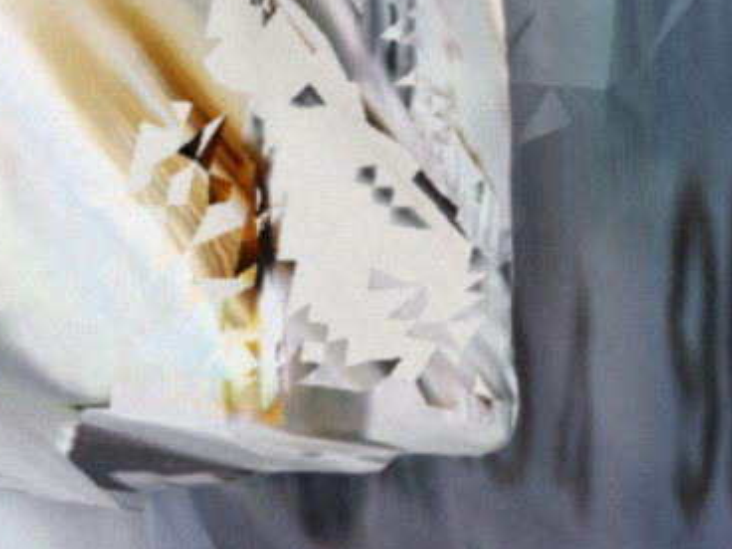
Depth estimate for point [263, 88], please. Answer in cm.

33.7 centimeters

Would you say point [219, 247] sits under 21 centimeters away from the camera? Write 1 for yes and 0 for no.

0

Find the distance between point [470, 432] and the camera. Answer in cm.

29.6 centimeters

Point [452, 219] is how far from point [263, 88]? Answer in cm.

6.5 centimeters

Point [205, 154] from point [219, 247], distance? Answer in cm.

2.5 centimeters

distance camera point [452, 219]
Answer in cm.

30.7 centimeters

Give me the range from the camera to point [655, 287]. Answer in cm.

30.3 centimeters

